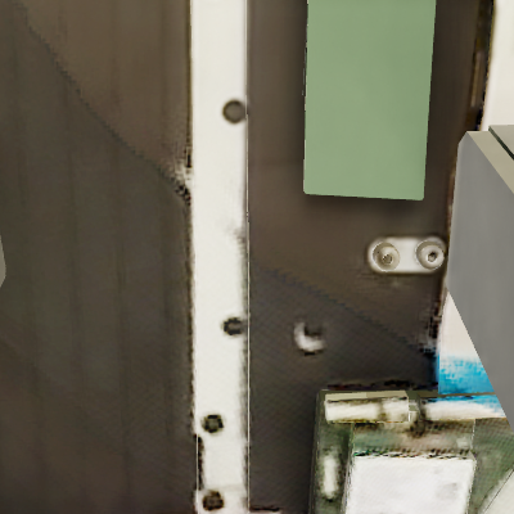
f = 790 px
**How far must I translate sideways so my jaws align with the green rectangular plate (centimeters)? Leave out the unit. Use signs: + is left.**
-2.5

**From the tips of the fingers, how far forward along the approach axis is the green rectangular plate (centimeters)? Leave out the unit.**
5.4

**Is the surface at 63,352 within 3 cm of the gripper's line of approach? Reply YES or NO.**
NO.

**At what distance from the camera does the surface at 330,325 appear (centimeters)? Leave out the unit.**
13.9

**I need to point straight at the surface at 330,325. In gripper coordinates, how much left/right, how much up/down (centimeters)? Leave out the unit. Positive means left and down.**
[-1.8, 4.5]

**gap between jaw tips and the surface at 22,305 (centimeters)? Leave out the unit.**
7.3

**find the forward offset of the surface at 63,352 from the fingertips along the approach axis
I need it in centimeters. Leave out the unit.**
4.6

